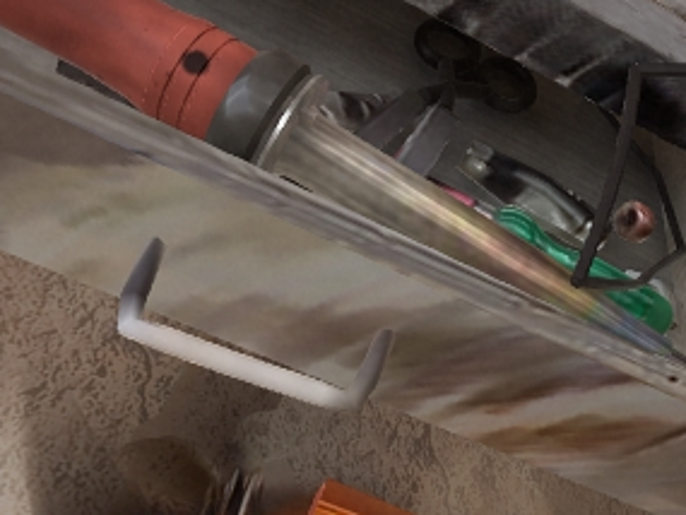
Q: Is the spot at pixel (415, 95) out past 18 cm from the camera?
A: yep
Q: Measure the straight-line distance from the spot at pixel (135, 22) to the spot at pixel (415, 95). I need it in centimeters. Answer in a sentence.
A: I get 12.0 cm.
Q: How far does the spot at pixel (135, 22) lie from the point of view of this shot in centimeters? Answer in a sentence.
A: The depth is 20.5 cm.
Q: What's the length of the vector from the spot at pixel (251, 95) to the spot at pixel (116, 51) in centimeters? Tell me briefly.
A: Straight line: 3.8 cm.
